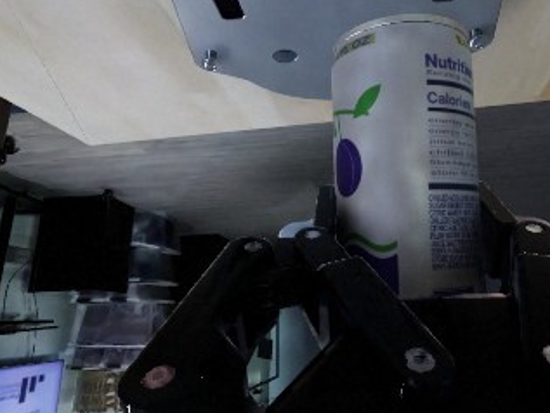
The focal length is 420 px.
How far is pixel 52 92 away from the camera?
0.37 meters

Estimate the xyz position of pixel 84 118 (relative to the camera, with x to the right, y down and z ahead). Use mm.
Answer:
(-172, -83, 414)

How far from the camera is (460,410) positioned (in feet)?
0.23

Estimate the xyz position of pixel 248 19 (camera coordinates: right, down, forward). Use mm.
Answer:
(-11, -101, 227)

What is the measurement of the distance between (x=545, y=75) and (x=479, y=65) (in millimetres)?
63

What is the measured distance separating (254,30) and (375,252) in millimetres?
161

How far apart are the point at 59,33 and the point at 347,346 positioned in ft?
0.97

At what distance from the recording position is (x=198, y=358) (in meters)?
0.08

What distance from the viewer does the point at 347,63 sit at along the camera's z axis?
142 millimetres

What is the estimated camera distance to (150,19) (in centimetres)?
27.5

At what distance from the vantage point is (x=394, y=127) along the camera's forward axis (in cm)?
13.0

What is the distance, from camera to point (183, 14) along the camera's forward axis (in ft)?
0.74

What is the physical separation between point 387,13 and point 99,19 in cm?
18.2

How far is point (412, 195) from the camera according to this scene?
127 millimetres

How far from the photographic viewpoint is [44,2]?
0.27 m

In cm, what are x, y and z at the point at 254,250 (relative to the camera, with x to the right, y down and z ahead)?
(-0.4, 1.2, 12.0)
